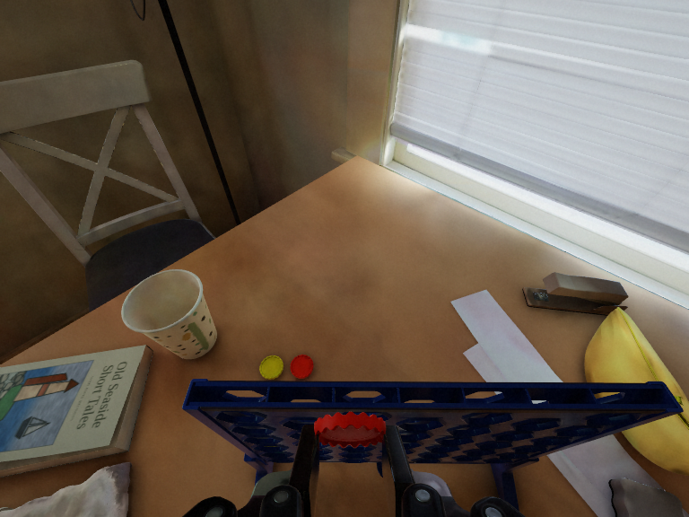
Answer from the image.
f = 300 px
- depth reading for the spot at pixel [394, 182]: 0.706 m
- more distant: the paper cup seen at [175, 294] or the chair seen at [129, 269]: the chair
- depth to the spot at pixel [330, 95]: 0.801 m
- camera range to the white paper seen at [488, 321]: 0.459 m
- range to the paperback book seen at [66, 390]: 0.359 m
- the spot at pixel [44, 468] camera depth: 0.331 m
